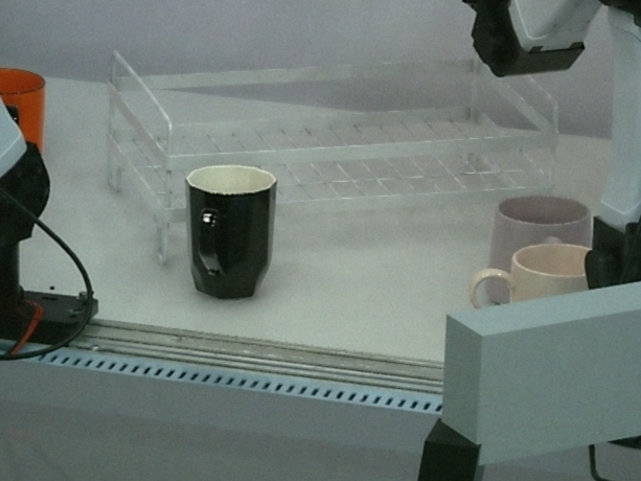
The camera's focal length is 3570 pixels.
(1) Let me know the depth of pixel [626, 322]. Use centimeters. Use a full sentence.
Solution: Relative to the camera, pixel [626, 322] sits at a depth of 231 cm.
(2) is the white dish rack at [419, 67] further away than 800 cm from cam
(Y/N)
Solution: N
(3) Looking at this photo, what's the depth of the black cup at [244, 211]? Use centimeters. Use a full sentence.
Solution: By my estimate, the black cup at [244, 211] is 331 cm from the camera.
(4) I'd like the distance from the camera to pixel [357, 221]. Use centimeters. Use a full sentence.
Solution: In this image, the depth of pixel [357, 221] is roughly 358 cm.
